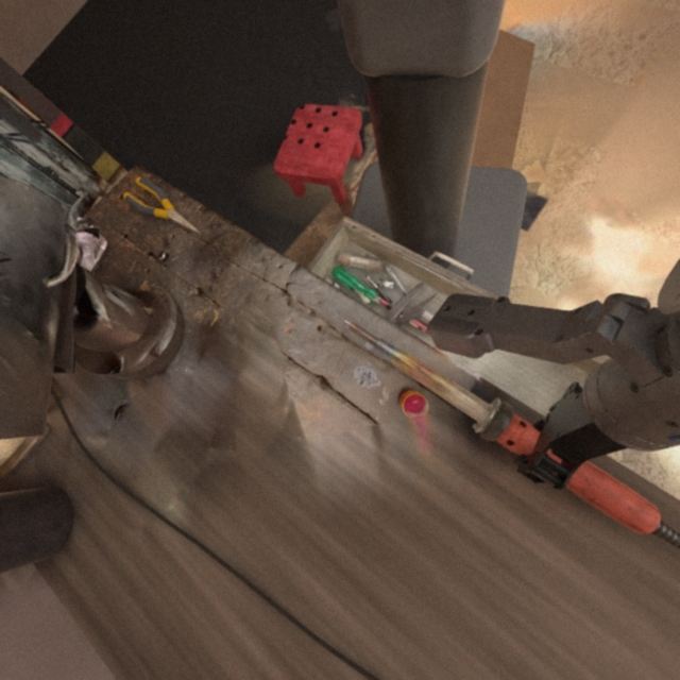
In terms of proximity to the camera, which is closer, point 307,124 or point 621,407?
point 621,407

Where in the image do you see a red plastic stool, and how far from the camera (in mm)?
[318, 155], 1274 mm

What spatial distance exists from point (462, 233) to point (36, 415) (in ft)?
3.216

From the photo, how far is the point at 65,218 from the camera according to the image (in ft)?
1.198

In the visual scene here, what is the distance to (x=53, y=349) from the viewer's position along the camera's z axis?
0.354 metres

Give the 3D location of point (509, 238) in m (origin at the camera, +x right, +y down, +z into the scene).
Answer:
(0.451, -0.270, 0.973)

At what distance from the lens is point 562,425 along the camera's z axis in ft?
0.909

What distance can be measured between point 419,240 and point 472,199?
33.7 cm

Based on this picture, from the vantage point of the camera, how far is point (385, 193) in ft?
2.414

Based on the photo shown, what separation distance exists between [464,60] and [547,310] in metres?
0.353

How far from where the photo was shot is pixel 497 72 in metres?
1.255

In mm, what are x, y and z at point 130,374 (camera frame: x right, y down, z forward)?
(-276, 45, 479)

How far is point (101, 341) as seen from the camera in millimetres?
437

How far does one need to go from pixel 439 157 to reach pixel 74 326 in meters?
0.548

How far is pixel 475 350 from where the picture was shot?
25.8cm

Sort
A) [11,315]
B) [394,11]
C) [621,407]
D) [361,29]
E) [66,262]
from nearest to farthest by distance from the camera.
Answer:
[621,407]
[11,315]
[66,262]
[394,11]
[361,29]

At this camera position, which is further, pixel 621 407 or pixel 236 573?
pixel 236 573

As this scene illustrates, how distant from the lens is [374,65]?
0.447 meters
